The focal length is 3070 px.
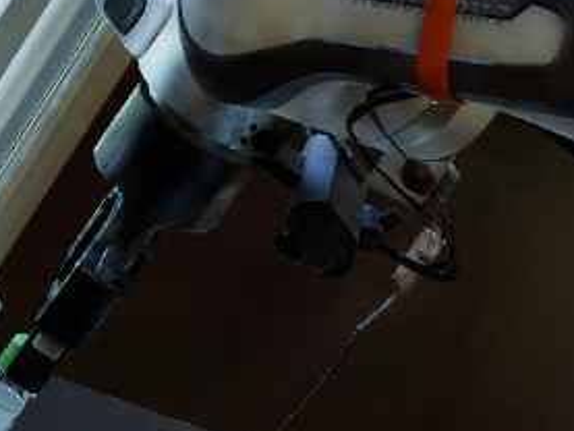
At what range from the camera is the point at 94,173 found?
2.87m

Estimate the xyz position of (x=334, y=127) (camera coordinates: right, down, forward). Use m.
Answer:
(0.023, -0.042, 1.463)

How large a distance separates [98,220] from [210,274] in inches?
54.30

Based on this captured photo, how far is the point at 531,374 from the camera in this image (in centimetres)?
317.7

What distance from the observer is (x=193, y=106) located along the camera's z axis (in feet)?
5.07

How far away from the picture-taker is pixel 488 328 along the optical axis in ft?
10.25

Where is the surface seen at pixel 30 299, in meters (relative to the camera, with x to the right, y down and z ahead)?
(-0.245, 0.080, 2.922)

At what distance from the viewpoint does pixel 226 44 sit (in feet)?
4.62

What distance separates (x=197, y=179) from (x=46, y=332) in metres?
0.12

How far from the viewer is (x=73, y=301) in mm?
1568

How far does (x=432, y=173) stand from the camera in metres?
2.96

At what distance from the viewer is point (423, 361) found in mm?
3121

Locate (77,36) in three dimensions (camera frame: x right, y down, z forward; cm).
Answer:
(-19.1, -16.3, 279.3)

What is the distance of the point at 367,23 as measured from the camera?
53.96 inches
